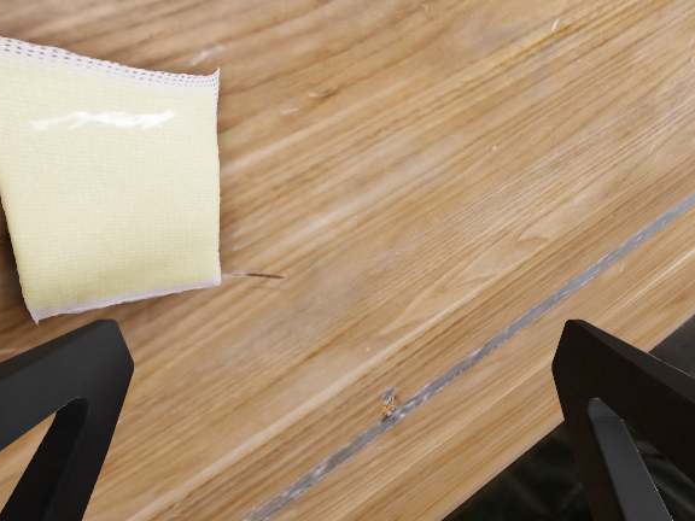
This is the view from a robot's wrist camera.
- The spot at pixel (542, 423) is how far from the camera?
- around 538 mm
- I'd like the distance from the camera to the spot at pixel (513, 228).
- around 318 mm
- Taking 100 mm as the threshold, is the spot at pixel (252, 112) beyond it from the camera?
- yep
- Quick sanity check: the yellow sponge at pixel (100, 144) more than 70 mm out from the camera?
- yep
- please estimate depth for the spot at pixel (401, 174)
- around 245 mm
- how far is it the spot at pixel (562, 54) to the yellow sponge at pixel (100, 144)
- around 257 mm
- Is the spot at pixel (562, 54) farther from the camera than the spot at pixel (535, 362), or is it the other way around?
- the spot at pixel (535, 362)
